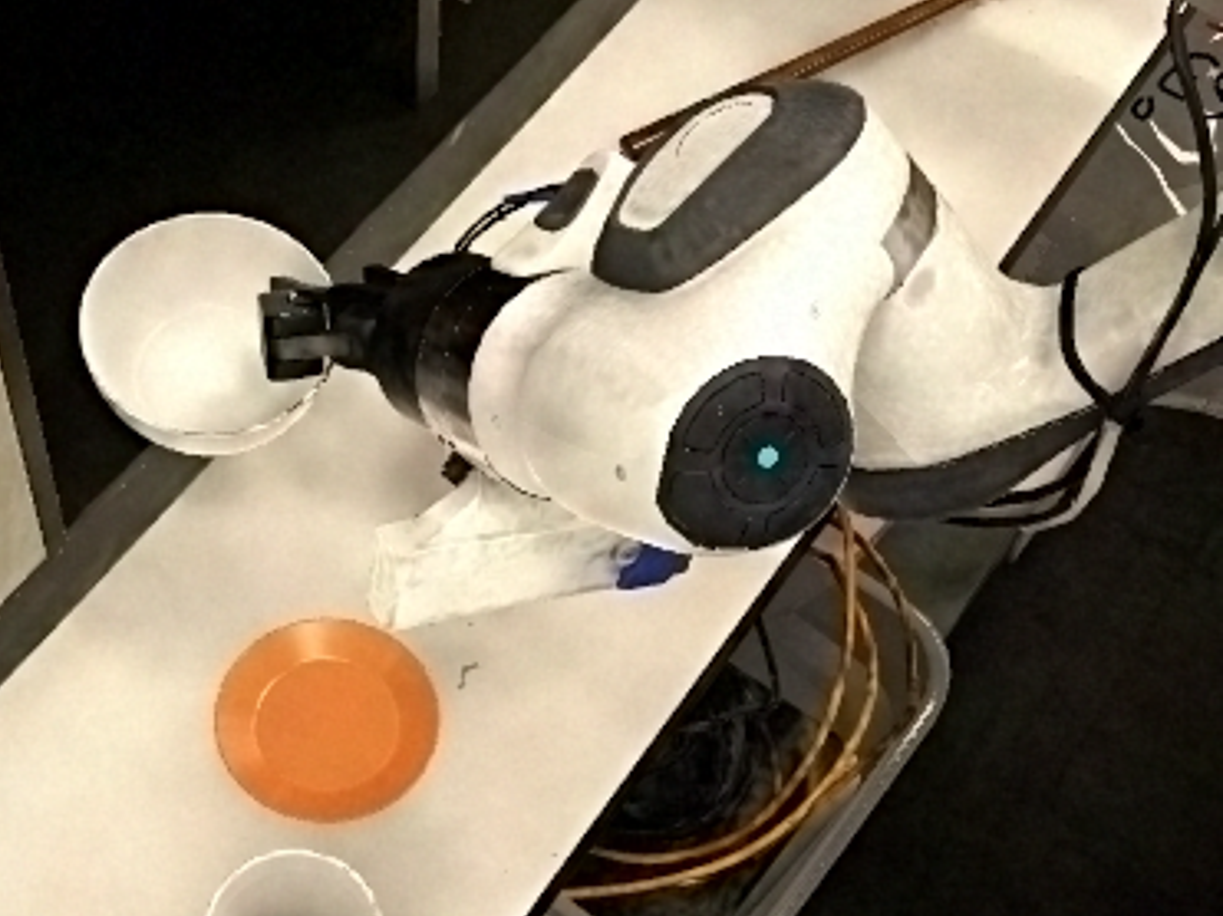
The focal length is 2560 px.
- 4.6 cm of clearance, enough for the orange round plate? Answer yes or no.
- no
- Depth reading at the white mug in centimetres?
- 105.9 cm
